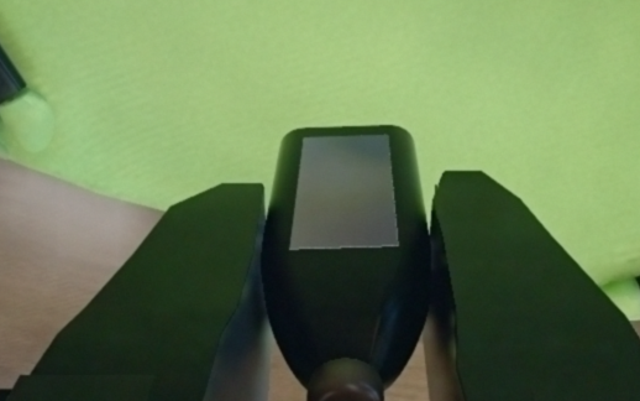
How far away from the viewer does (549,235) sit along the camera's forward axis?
74 mm

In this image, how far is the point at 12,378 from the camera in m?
0.226

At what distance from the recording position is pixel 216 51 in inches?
6.27

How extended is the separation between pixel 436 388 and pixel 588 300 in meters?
0.023

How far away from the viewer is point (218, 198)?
8.8 centimetres

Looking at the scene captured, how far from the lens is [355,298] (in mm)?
74

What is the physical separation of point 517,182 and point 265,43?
75 millimetres

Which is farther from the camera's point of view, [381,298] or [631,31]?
[631,31]

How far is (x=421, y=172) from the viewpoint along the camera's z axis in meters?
0.175

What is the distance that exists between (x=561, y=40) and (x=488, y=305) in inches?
4.31

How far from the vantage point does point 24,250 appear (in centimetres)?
19.7

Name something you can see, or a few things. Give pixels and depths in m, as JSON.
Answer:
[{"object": "black bottle", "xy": [326, 277], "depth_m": 0.076}]

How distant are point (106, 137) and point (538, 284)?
5.19 inches

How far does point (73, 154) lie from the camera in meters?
0.172

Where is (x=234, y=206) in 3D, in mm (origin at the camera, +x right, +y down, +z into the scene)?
(-11, 1, 86)

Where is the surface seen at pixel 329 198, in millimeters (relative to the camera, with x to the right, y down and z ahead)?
(1, 0, 89)

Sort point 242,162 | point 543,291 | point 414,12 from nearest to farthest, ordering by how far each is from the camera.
point 543,291, point 414,12, point 242,162

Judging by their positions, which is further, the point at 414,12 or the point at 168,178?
the point at 168,178
